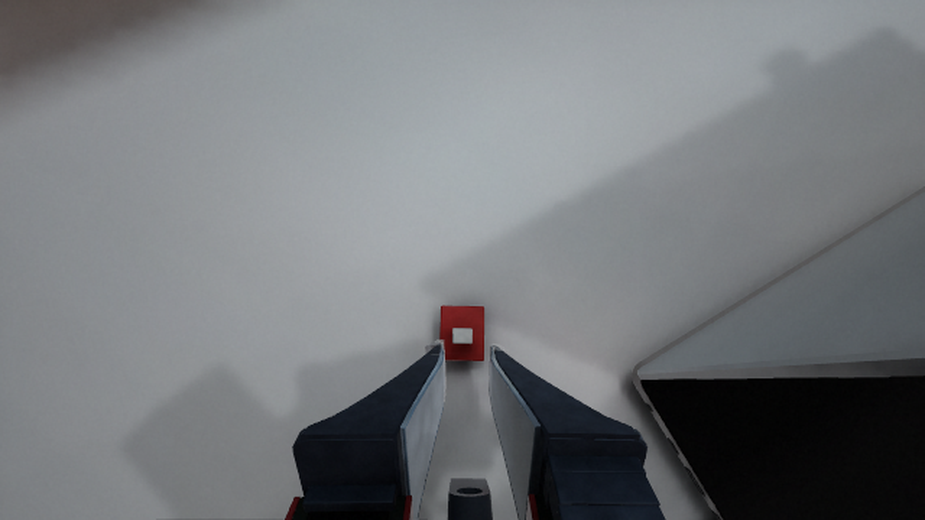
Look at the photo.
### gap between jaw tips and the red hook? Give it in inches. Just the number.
0.9

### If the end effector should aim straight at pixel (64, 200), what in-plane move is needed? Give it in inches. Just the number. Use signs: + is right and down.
(-9.6, -2.4)

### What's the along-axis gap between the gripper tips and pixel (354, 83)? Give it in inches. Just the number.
4.5

